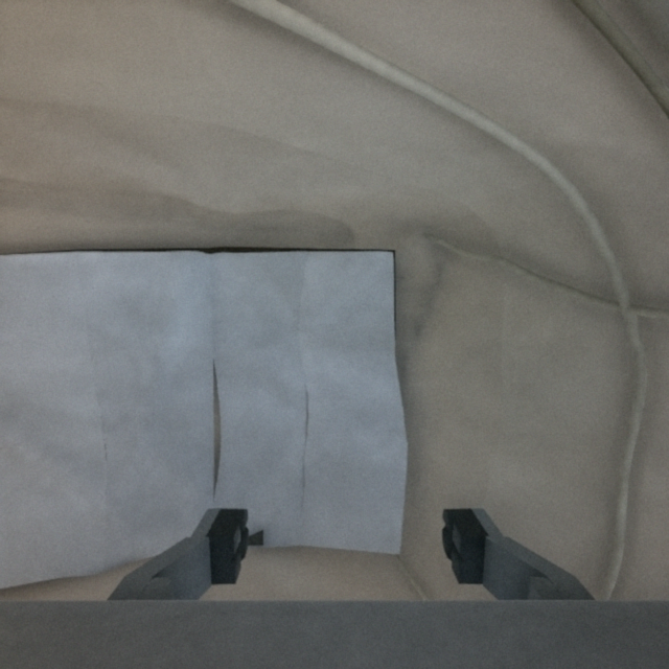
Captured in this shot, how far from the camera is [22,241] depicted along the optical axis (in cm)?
15.9

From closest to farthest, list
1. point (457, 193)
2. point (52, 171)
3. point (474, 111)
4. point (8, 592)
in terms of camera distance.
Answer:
point (474, 111) < point (457, 193) < point (52, 171) < point (8, 592)

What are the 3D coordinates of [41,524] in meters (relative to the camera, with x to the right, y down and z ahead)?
(-0.163, 0.105, 0.178)

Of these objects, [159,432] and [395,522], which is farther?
[159,432]

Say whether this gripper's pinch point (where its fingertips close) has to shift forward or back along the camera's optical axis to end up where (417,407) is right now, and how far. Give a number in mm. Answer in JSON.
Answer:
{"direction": "forward", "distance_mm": 60}

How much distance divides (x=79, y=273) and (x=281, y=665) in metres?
0.17

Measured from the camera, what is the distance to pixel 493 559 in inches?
4.11

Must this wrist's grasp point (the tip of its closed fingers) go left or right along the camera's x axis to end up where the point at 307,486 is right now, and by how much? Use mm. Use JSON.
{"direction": "left", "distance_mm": 21}

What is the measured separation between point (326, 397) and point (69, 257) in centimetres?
14.7

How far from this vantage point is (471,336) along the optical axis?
0.15 m

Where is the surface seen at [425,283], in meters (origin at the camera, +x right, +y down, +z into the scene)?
(0.048, -0.027, 0.170)

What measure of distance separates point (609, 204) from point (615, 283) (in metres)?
0.02

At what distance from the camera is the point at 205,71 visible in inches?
2.56

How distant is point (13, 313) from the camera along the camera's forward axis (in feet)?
0.49

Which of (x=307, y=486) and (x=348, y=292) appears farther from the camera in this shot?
(x=307, y=486)

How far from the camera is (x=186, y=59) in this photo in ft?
0.20

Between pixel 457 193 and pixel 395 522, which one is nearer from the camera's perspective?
pixel 457 193

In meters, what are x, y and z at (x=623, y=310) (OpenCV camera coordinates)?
(0.082, -0.007, 0.091)

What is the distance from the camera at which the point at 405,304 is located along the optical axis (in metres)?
0.17

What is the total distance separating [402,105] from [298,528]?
0.744 feet

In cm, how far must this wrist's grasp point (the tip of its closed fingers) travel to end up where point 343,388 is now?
7.2

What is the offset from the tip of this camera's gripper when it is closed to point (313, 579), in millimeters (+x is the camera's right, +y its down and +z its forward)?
(-17, 73, 65)

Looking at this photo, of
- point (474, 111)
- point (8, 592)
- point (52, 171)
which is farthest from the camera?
point (8, 592)

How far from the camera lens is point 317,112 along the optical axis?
7.3cm

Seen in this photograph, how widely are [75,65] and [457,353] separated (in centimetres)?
16.1

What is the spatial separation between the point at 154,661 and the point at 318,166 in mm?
133

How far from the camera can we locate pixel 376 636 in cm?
6.6
